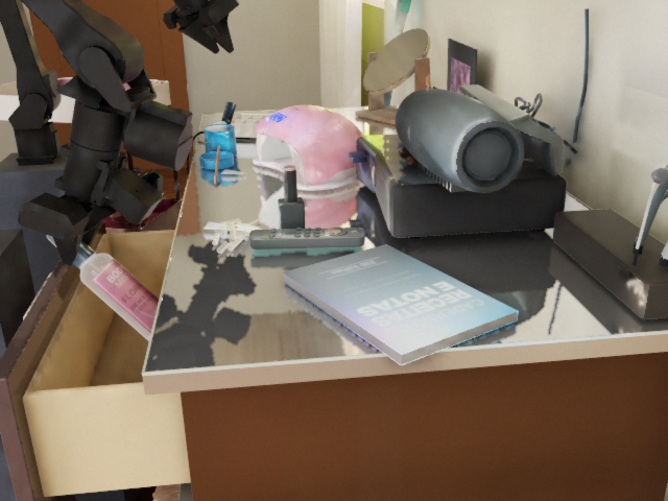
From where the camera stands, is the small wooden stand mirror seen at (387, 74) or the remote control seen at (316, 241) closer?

remote control

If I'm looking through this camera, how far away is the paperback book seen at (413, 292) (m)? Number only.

0.722

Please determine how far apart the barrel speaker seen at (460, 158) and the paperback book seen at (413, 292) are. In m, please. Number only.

0.156

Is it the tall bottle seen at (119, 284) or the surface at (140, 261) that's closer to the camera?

tall bottle seen at (119, 284)

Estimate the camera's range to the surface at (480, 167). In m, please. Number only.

0.773

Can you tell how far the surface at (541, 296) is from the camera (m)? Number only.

0.739

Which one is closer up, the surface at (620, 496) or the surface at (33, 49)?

surface at (620, 496)

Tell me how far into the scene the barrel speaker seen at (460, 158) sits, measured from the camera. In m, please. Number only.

0.753

